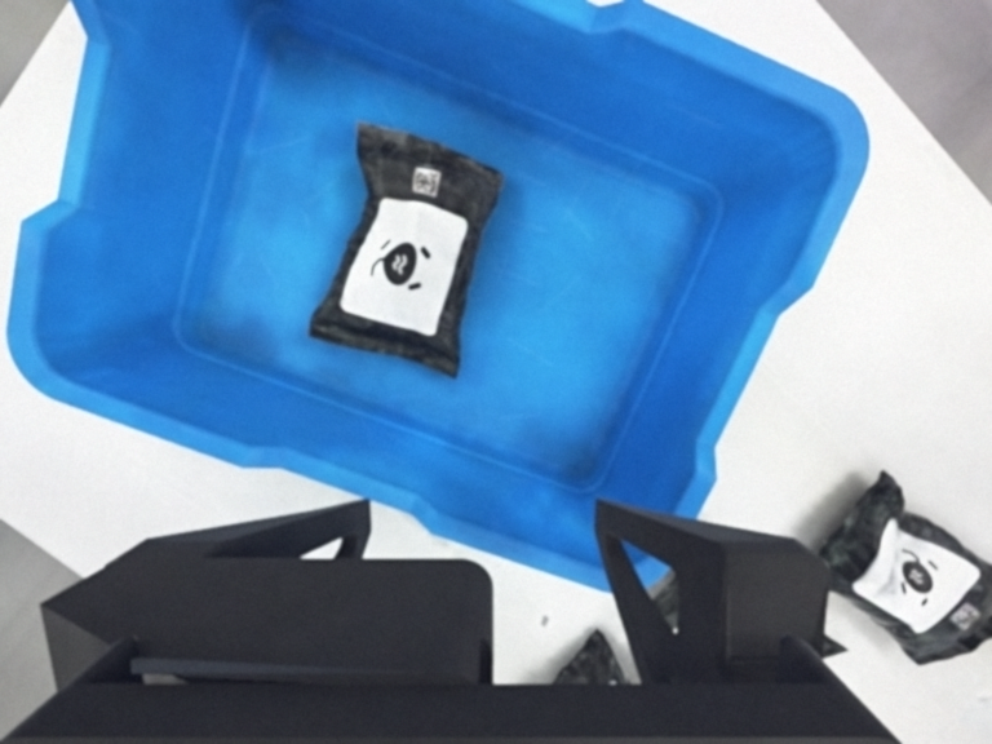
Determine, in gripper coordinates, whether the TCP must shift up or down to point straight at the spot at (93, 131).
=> up
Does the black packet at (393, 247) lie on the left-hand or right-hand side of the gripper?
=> left
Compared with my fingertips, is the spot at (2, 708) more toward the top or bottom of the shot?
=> bottom
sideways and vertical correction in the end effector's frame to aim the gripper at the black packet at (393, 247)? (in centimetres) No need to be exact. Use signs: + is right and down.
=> (-5, -11)
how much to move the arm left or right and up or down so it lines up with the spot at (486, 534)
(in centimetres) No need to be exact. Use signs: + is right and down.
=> (0, 2)
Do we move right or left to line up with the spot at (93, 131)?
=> left
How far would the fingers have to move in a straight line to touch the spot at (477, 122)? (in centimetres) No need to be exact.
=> 21
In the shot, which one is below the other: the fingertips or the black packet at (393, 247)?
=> the fingertips
